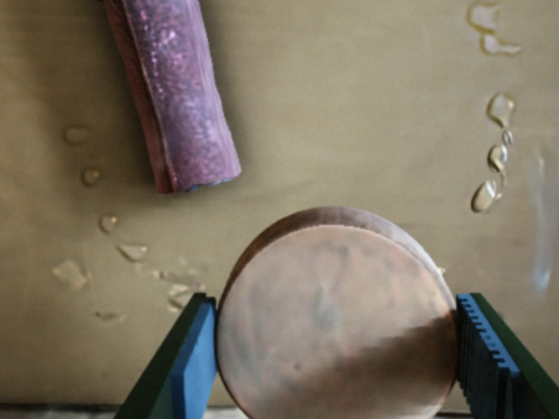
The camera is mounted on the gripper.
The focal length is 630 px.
Please report the distance between the lens and the spot at (106,169). Answer in a sentence.
=> The depth of the spot at (106,169) is 25.4 cm.
Please report the distance between the lens and the wooden disc @ (317,341). Answer in a sentence.
=> The depth of the wooden disc @ (317,341) is 17.6 cm.
Please report the distance between the lens and the purple cylinder @ (158,12). Answer in a sentence.
=> The depth of the purple cylinder @ (158,12) is 21.8 cm.
Please report the distance between the lens and the spot at (210,161). Answer in a sentence.
=> The depth of the spot at (210,161) is 22.6 cm.
Please report the distance between the lens and the spot at (515,78). Answer in a sentence.
=> The depth of the spot at (515,78) is 24.5 cm.
Please report the distance between the lens and the spot at (499,397). Answer in a sentence.
=> The depth of the spot at (499,397) is 13.9 cm.
How far from the camera would you say the spot at (4,235) is? Answer in a sentence.
=> The distance from the camera to the spot at (4,235) is 25.9 cm.
What's the camera's distance to the spot at (397,184)? Answer in a sentence.
=> Looking through the camera, the spot at (397,184) is about 25.2 cm away.
